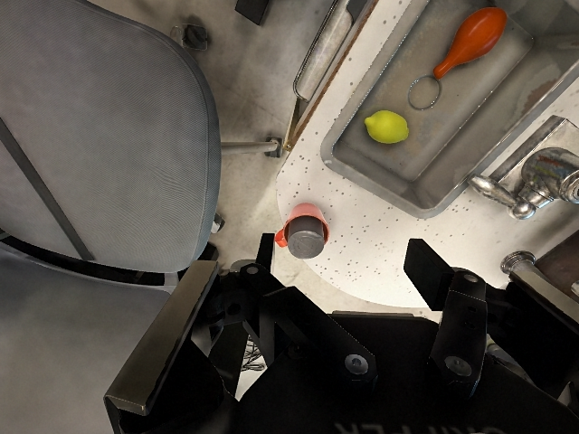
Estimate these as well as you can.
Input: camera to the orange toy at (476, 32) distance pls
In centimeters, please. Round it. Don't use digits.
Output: Twenty-nine centimetres.
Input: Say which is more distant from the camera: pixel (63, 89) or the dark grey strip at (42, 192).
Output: The dark grey strip at (42, 192).
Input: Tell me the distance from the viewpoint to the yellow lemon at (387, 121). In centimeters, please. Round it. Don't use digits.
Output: Thirty-four centimetres.
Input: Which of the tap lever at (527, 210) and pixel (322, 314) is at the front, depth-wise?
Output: Pixel (322, 314).
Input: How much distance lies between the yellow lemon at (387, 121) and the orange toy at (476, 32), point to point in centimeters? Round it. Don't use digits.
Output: Twelve centimetres.
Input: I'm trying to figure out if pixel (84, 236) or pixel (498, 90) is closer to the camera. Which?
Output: Pixel (498, 90).
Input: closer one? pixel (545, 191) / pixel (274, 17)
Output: Pixel (545, 191).
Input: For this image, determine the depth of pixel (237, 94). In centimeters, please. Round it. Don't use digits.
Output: Eighty-two centimetres.
